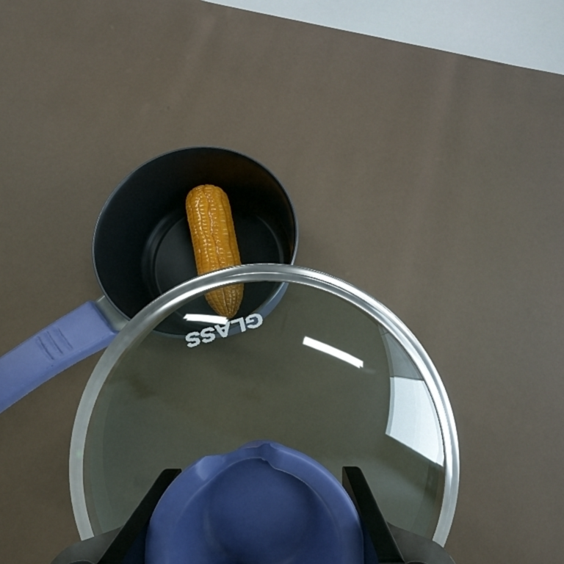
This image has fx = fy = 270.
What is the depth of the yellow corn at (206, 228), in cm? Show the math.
Physical span ≈ 4.4 cm
Edge pixels: (190, 232), (233, 224)
Span in the image = √((233 - 190)² + (232 - 224)²) = 44 px
Distance = focal length · physical span / span in the image = 270 · 4.4 / 44 = 27.0 cm
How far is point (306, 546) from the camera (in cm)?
8.7
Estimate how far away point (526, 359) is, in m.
0.269
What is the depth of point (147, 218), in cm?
28.6
